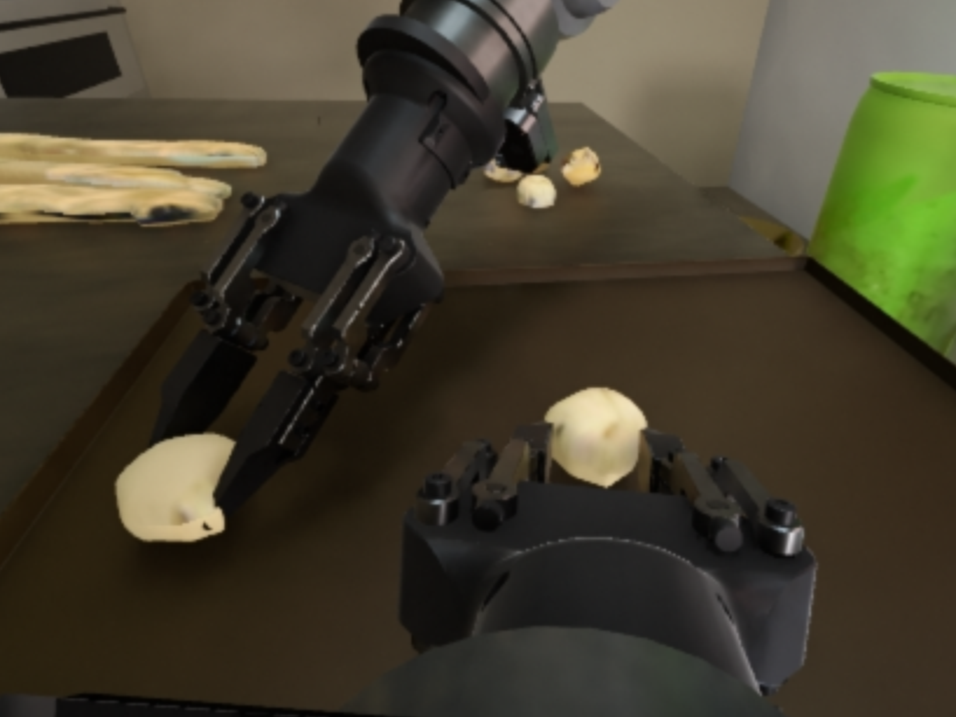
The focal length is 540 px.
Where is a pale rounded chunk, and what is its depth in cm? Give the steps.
Position in the image: (580, 430)
Opposite edges: (544, 417), (637, 448)
Size in pixels = sqrt((637 - 544)^2 + (448 - 417)^2) = 98 px
Actual size ≈ 3.9 cm
Distance from the camera = focal length * actual size / size in pixels = 540 * 3.9 / 98 = 21.5 cm
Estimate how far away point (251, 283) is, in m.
0.22
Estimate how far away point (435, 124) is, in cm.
22.5
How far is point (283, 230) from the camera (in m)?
0.23
